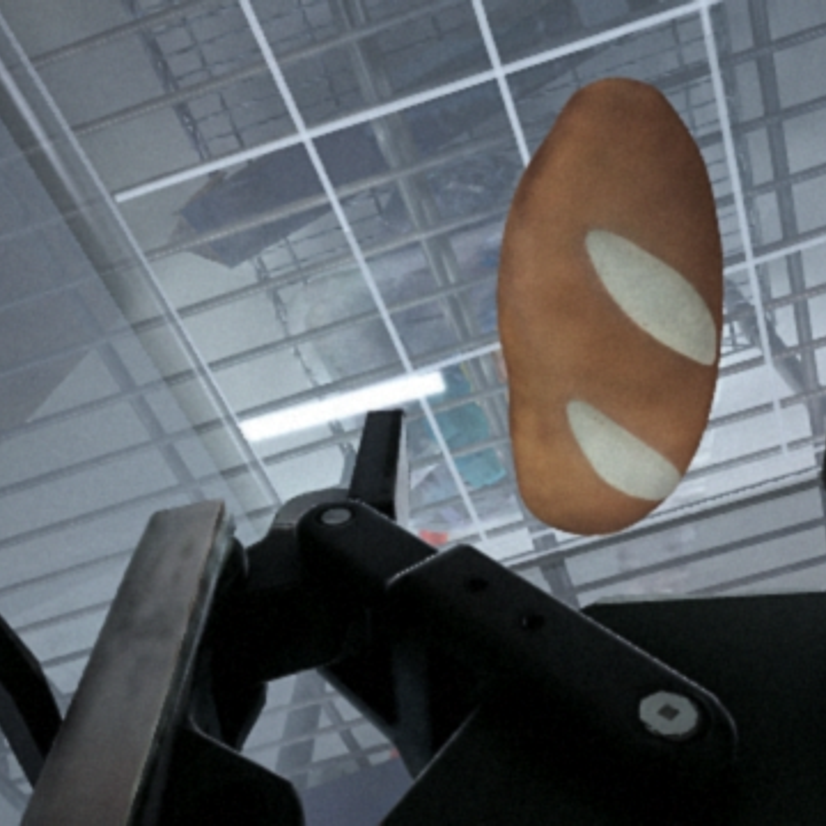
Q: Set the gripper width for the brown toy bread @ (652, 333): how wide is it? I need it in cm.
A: 6.3 centimeters
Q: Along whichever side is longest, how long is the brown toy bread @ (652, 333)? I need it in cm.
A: 12.9 centimeters
